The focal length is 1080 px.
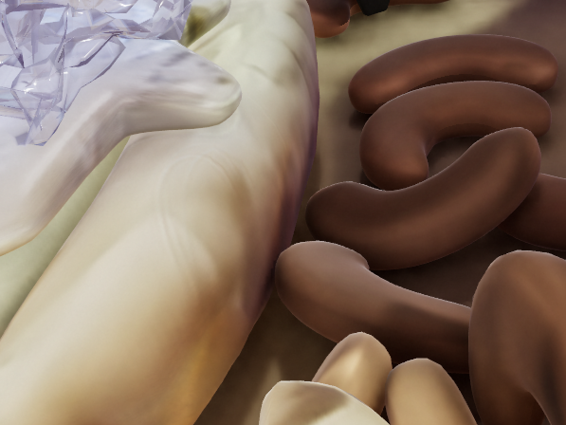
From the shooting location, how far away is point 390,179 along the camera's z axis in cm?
43.1

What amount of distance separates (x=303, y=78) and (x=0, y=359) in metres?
0.20

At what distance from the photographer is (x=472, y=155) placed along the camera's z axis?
388 mm

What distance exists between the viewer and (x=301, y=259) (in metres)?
0.35

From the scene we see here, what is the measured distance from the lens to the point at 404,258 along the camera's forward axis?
1.236 ft

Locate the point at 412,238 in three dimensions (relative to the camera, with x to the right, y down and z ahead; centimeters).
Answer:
(4.5, 0.9, 37.3)

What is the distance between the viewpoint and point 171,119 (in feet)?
1.15

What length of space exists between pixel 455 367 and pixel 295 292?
55 millimetres

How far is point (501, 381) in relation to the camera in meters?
0.28

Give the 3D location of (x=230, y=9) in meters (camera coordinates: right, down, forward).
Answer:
(-0.021, -0.082, 0.448)

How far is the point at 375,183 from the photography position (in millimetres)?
440

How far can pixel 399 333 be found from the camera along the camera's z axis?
31.4 centimetres

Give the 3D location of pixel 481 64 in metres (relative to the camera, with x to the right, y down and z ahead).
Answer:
(0.093, -0.069, 0.510)

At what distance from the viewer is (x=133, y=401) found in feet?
0.90

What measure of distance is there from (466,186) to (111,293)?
144 mm
